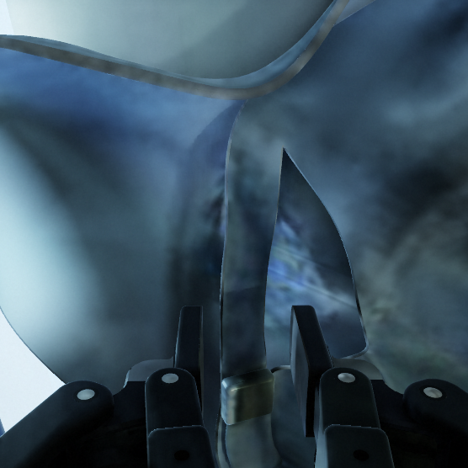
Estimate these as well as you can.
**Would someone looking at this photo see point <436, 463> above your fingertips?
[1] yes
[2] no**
2

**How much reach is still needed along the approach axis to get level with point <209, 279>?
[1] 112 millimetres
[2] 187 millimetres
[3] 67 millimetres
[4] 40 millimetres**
4

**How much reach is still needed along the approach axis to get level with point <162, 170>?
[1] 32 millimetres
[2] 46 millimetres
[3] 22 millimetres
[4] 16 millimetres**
1

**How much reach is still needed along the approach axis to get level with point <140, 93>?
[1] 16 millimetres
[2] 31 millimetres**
1

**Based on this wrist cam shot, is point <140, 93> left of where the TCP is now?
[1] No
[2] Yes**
2

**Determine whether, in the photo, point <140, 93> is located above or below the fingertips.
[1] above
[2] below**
1

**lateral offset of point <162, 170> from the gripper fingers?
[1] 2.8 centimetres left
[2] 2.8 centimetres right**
1

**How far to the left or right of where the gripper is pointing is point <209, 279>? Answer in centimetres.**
1.2 centimetres left.

